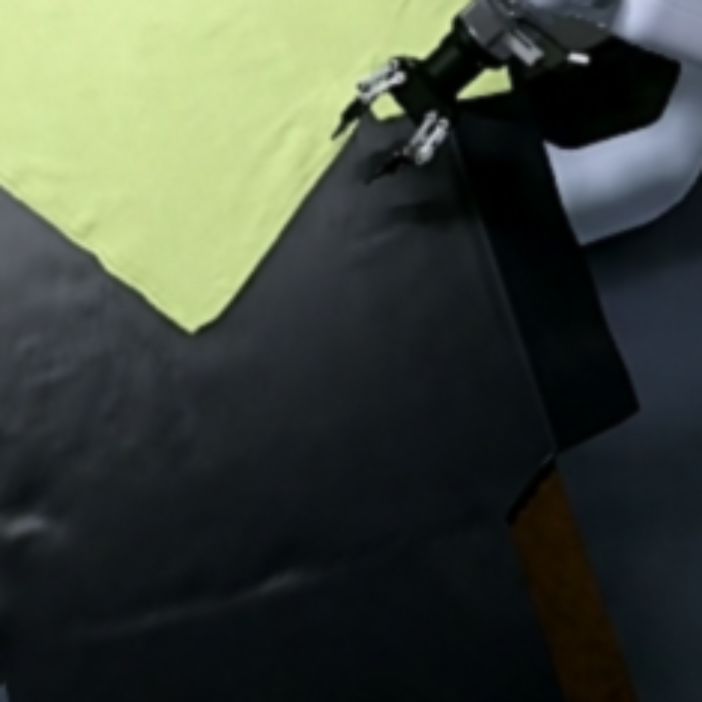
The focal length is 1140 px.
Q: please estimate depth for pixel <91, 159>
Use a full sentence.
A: Pixel <91, 159> has a depth from the camera of 119.5cm.
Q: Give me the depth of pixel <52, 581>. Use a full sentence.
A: The camera sees pixel <52, 581> at a depth of 113.2cm.
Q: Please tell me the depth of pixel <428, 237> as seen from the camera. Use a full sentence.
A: Relative to the camera, pixel <428, 237> sits at a depth of 123.0cm.
